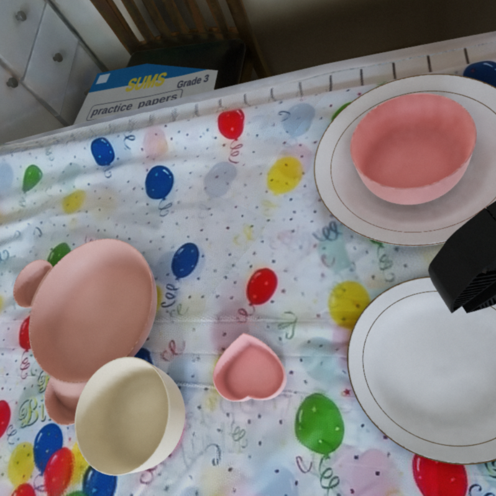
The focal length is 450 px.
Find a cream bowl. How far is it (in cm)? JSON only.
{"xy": [130, 418], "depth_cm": 48.5}
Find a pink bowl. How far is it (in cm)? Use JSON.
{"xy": [387, 158], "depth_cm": 48.4}
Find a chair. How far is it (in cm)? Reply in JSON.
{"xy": [216, 46], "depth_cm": 114.5}
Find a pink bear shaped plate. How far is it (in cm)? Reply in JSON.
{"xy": [79, 298], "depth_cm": 58.3}
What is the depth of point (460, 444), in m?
0.352
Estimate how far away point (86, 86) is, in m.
1.339
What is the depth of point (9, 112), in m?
1.045
